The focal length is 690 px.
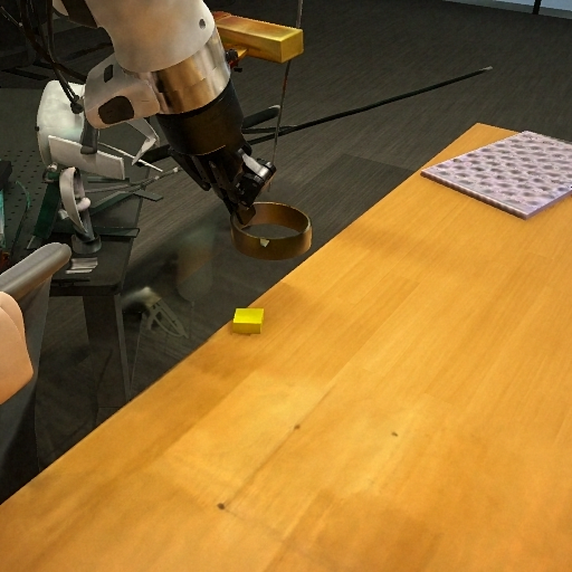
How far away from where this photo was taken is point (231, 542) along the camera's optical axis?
515 millimetres

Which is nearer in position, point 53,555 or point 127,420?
point 53,555

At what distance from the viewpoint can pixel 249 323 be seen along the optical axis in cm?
71.9

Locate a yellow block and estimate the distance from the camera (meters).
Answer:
(245,315), 0.729 meters

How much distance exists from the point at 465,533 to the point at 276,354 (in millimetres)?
256

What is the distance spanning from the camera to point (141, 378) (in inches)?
77.07

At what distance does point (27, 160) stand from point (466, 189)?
0.87 m

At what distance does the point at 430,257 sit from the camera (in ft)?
2.86

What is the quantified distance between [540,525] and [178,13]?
0.49 meters

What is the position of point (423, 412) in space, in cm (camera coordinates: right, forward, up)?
(12.8, 63.8, -11.8)

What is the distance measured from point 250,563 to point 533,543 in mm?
216

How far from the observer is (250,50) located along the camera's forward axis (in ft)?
2.07

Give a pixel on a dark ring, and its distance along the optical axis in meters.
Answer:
[289,242], 0.695 meters

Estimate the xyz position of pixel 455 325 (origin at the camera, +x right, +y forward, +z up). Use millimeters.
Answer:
(186, 754, -44)

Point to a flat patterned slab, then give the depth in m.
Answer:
(532,159), 1.124 m

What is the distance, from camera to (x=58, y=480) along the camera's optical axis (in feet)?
1.83

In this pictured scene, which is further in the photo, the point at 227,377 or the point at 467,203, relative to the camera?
the point at 467,203

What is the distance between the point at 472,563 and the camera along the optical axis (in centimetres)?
50.8

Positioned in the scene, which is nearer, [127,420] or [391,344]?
[127,420]

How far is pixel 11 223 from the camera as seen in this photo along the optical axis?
1162 millimetres
